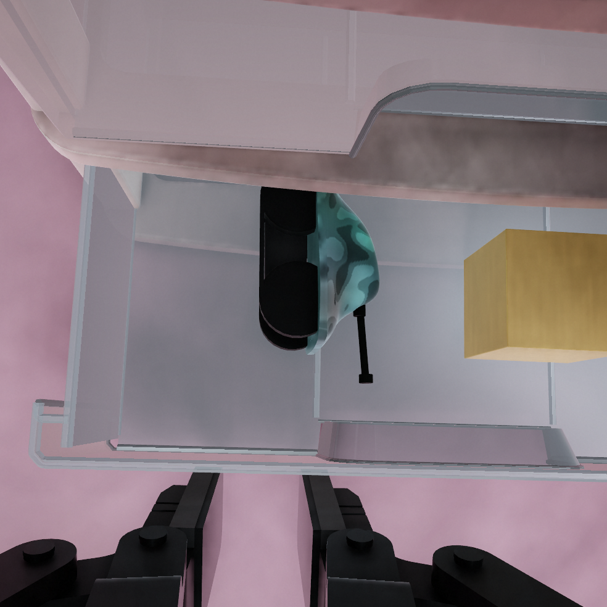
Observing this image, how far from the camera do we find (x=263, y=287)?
0.506 feet

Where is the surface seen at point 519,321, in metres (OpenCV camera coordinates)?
(0.057, 0.005, 0.158)

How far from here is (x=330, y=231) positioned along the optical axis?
0.157 meters

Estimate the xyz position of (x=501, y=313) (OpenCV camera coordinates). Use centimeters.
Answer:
(5.4, 0.3, 16.1)

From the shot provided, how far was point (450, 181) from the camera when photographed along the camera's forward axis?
0.133 meters

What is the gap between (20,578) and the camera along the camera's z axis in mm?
90

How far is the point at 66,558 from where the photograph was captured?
9.7cm

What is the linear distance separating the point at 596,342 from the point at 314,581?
9.8 cm

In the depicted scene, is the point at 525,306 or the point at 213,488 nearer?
the point at 213,488

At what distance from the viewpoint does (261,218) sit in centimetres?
15.8

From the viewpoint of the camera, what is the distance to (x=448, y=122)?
5.35 inches

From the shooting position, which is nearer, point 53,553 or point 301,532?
point 53,553

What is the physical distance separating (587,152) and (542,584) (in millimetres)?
94

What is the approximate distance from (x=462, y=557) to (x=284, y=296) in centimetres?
7.8

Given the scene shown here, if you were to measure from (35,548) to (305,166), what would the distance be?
0.091 metres

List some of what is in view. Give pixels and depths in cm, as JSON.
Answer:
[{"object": "yellow block", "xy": [518, 298], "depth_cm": 15.9}]

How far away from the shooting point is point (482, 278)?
0.177 metres

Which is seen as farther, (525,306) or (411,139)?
(525,306)
